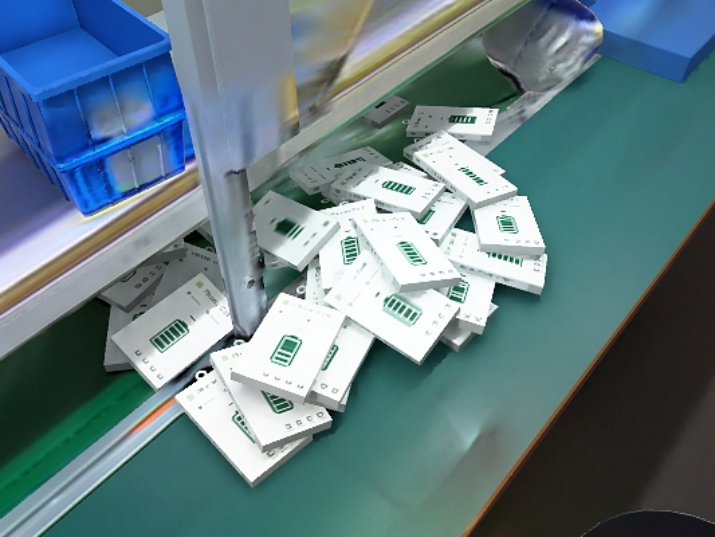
Give me the direct distance from the blue bin at (140, 159) to the point at (415, 228). Report lengths in mm. -> about 355 mm
Which is closest to the camera between the point at (526, 246) and the blue bin at (140, 159)? -> the blue bin at (140, 159)
Checking: how far is the point at (492, 251) from the point at (101, 189)? Report lengths in mm. -> about 473 mm
